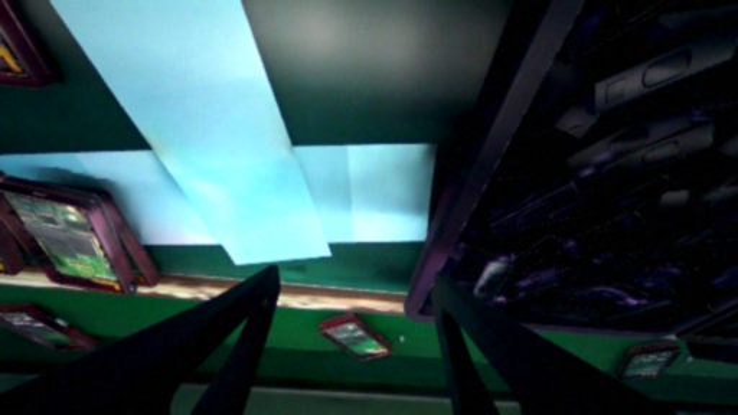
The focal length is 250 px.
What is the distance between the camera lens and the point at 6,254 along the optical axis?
21.4 cm

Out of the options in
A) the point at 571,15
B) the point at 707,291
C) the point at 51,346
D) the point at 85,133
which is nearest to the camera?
the point at 571,15

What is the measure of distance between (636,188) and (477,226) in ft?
0.262

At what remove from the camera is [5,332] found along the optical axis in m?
0.366

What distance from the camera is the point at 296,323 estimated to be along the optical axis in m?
0.339

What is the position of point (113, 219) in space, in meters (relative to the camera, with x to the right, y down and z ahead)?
(-0.188, 0.009, 0.186)

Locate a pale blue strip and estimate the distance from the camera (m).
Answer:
(154,67), 0.133 m

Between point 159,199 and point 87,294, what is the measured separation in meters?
0.238

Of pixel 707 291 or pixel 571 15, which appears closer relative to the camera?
pixel 571 15

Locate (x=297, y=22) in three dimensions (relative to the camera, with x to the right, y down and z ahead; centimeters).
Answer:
(-3.5, -9.0, 12.3)

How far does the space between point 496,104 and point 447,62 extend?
4.0 centimetres

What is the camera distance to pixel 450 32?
12.4 centimetres

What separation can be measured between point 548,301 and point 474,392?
0.516 ft

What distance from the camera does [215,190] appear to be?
18.2 centimetres

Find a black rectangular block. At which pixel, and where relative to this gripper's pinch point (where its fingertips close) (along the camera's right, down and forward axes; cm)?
[495,273], offset (9.2, 1.3, 5.9)

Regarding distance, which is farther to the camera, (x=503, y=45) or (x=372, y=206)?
(x=372, y=206)

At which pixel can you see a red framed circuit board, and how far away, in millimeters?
(368, 339), 337 millimeters

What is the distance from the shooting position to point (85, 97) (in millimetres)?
146

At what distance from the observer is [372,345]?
1.153 ft

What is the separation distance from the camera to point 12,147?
0.166 metres
